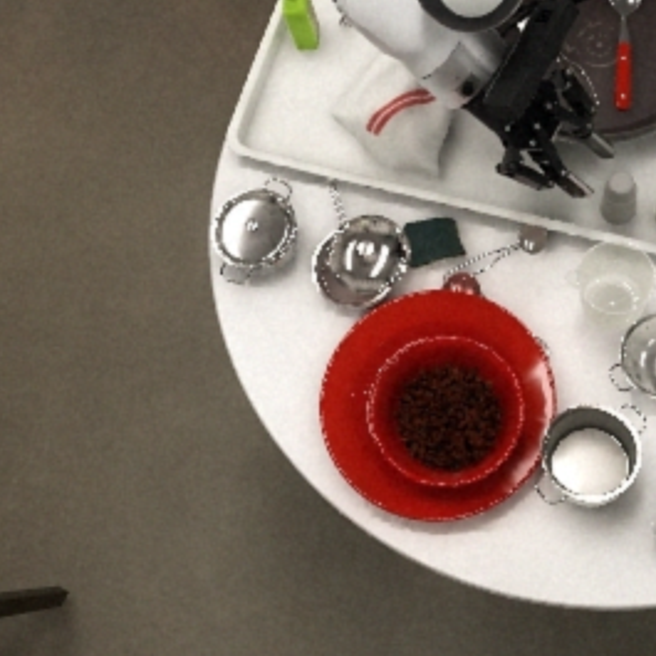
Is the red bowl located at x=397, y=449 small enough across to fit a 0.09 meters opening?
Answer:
no
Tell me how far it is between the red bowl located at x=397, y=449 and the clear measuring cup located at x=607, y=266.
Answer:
Around 0.31 meters.
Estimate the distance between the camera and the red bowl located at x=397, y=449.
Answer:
Roughly 1.26 meters from the viewpoint.
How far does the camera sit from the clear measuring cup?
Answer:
1.30 meters.
